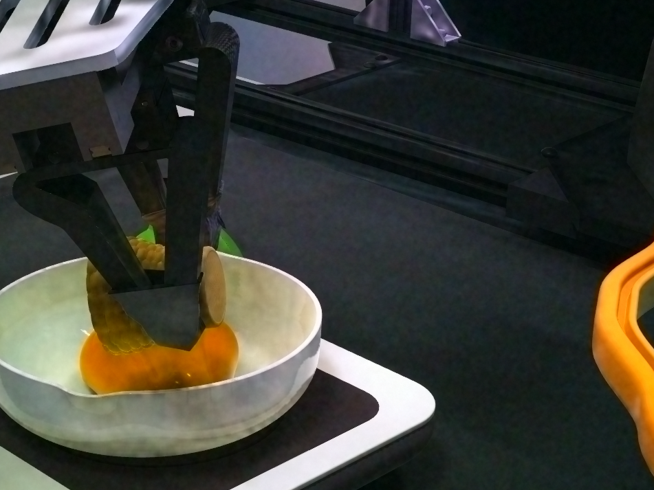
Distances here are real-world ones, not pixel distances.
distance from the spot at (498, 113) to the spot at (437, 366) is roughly 13 in
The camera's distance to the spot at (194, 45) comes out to 19 in.
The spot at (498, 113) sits 38 in from the camera.
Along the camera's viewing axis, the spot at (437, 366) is 26 in out.
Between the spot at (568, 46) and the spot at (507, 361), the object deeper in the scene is the spot at (568, 46).
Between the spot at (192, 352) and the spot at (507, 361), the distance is 7 in.
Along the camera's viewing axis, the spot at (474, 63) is 41 in out.
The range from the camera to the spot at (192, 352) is 21 in.
